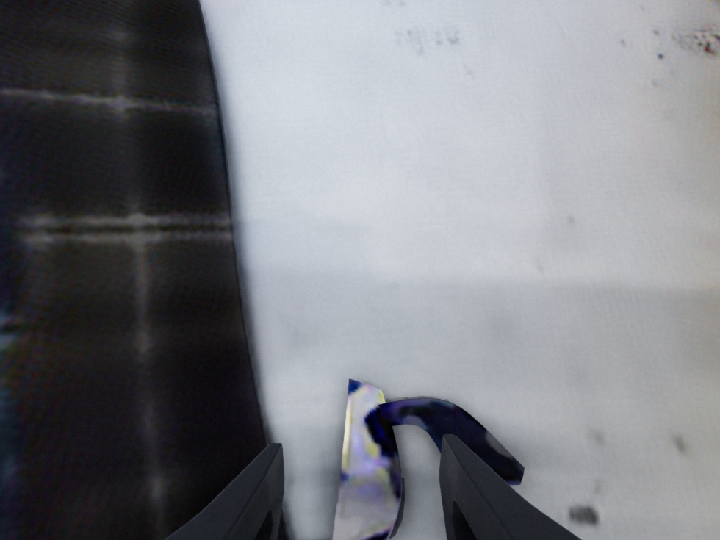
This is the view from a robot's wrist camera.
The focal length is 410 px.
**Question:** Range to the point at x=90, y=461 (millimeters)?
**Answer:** Roughly 102 mm.

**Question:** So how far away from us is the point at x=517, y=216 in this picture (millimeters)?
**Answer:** Roughly 152 mm.

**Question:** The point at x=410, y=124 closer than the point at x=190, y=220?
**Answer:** No.

